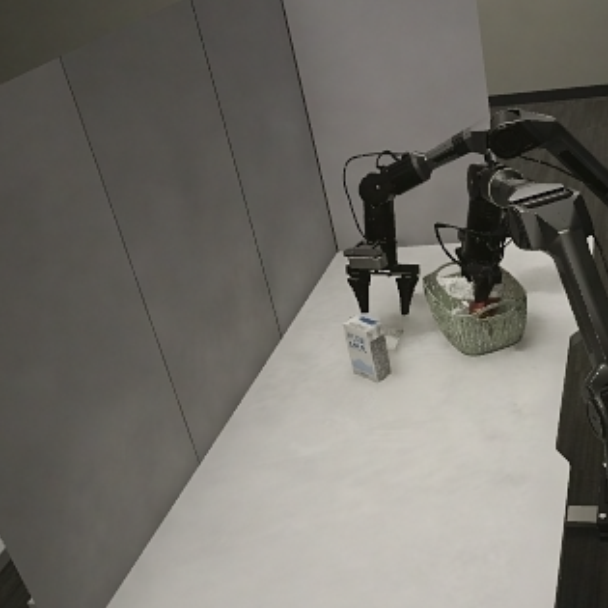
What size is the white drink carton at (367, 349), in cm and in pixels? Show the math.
True span ≈ 11.8 cm
Opposite edges: (361, 316), (374, 381)
Apparent span = √((374 - 361)² + (381 - 316)²) = 66 px
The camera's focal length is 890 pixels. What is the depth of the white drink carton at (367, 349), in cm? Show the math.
Distance = focal length · true span / apparent span = 890 · 11.8 / 66 = 159.1 cm
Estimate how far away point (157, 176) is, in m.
1.36
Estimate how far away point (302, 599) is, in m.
1.16
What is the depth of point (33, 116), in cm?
108.9
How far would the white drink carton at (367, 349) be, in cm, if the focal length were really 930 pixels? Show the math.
Distance = focal length · true span / apparent span = 930 · 11.8 / 66 = 166.3 cm
